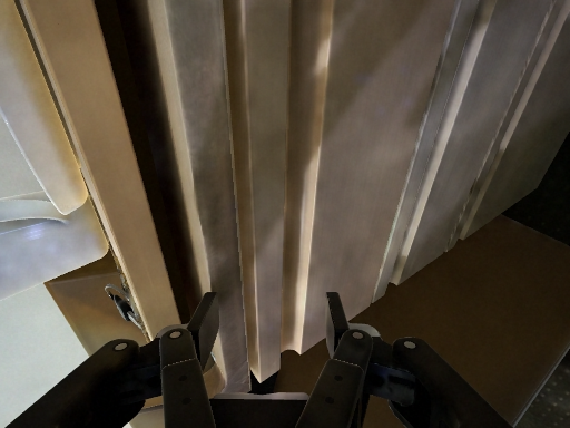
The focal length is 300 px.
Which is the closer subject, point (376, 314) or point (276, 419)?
point (276, 419)

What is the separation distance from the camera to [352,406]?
0.274ft

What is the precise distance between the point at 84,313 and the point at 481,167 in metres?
0.77

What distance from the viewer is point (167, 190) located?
0.19 m

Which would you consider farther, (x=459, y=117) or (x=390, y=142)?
(x=459, y=117)

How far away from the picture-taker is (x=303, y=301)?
0.23 metres

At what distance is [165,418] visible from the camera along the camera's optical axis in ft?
0.26

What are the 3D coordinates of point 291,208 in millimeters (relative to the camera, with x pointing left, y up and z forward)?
(-4, 3, 189)

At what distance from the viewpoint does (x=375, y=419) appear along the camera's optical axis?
0.31m

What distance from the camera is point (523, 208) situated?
2.087ft

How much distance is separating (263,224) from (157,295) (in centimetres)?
7.2

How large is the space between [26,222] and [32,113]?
0.19 meters

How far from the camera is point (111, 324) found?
0.69m

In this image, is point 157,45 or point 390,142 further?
point 390,142

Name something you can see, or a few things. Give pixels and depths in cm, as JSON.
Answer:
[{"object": "keys", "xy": [124, 311], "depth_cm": 22.4}]

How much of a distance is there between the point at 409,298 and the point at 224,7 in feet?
1.40

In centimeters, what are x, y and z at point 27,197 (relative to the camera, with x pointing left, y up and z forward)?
(23.8, 1.5, 28.2)

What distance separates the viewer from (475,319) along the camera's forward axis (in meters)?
0.41
